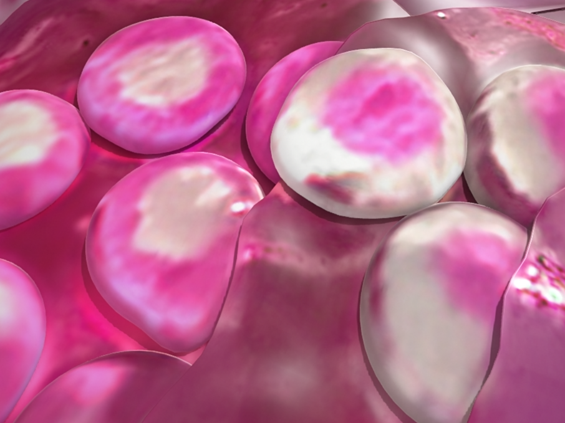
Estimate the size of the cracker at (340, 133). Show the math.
Actual span ≈ 8.4 cm
Endpoints: (272, 133), (466, 133)
Span in the image = 466 - 272 = 194 px
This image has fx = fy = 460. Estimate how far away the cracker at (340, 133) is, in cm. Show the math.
Distance = focal length * actual span / span in the image = 460 * 8.4 / 194 = 19.9 cm
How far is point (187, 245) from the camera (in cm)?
17.9
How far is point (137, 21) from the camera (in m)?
0.247
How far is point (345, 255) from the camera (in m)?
0.181
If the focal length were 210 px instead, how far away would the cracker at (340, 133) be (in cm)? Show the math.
Distance = focal length * actual span / span in the image = 210 * 8.4 / 194 = 9.1 cm
